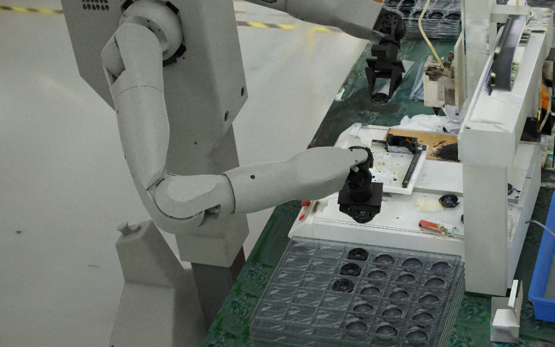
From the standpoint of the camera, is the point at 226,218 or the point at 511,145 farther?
the point at 226,218

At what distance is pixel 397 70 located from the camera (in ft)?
10.401

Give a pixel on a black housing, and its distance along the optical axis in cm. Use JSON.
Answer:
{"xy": [347, 286], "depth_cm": 278.0}

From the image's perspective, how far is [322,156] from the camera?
257.6 centimetres

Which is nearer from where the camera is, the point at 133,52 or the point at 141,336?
the point at 133,52

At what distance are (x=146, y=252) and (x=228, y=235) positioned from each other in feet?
1.008

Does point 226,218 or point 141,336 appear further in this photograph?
point 141,336

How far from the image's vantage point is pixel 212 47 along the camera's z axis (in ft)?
9.155

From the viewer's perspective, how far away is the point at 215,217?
2.529 m

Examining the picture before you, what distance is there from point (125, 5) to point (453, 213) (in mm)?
957

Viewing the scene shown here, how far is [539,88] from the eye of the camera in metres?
2.989

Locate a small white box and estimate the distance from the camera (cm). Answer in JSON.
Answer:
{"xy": [506, 323], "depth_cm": 266.2}

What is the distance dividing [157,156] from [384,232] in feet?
2.145

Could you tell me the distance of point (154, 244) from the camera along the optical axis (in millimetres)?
3366

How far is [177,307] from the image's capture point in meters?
3.398

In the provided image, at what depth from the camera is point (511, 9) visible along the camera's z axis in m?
2.776

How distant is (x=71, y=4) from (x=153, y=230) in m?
0.810

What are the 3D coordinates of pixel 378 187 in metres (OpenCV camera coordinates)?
(0.241, 0.033, 2.739)

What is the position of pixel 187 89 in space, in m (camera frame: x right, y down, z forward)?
(-0.225, -0.209, 2.871)
